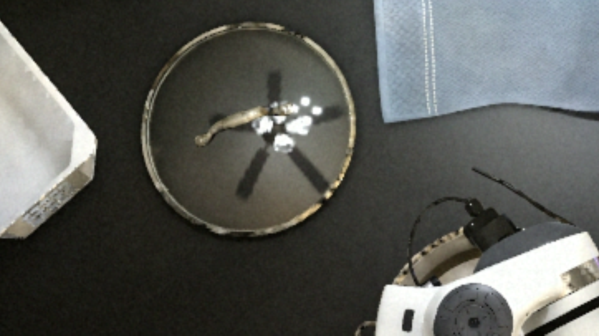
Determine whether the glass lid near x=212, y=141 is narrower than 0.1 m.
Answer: No
